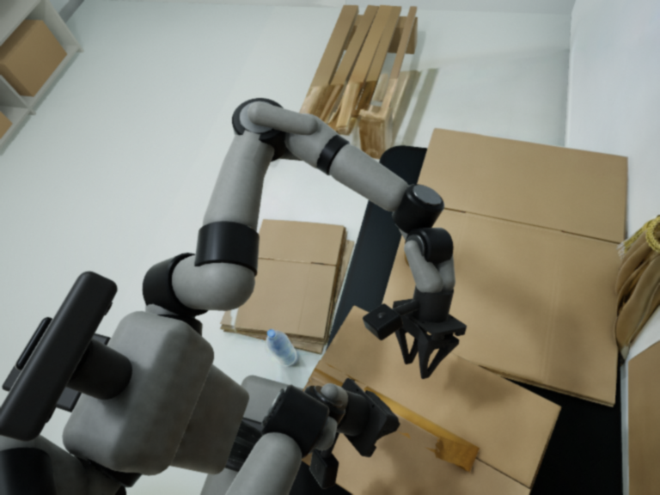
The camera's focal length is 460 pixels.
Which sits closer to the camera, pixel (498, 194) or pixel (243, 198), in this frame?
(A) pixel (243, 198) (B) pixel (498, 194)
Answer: A
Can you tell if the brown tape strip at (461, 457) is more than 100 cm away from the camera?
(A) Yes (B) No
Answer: B
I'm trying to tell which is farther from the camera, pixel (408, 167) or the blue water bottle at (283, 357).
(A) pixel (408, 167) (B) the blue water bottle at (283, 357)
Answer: B
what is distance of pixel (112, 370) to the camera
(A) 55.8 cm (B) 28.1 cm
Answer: A
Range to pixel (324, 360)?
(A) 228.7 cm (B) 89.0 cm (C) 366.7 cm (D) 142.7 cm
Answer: B
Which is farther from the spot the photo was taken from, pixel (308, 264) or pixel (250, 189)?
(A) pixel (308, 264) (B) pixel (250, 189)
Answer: A
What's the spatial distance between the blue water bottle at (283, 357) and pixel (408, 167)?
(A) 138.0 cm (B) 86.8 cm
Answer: B
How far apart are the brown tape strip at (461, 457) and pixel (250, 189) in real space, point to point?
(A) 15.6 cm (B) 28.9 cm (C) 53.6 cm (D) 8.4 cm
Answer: C
